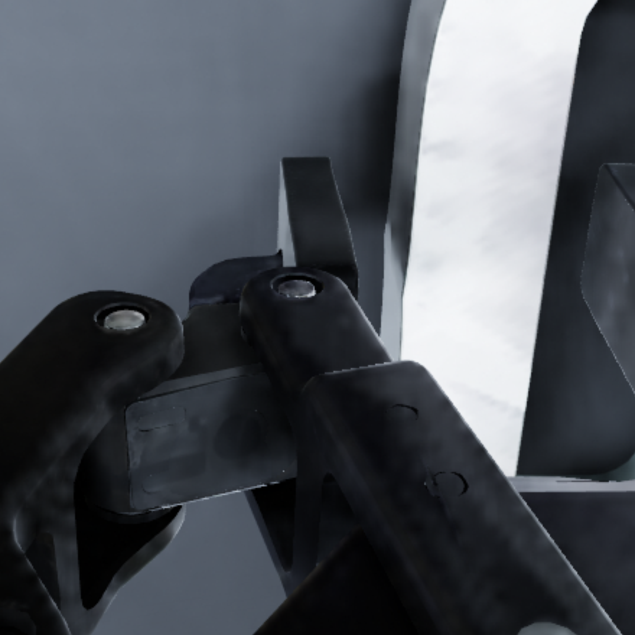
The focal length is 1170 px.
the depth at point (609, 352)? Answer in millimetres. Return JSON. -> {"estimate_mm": 203}
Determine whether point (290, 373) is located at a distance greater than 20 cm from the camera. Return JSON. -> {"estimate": false}
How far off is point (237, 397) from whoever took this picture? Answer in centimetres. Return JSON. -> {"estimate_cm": 12}
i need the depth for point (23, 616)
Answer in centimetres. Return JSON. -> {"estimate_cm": 8}
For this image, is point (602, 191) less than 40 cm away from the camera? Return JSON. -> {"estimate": true}
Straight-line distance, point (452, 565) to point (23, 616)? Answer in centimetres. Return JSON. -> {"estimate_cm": 3}
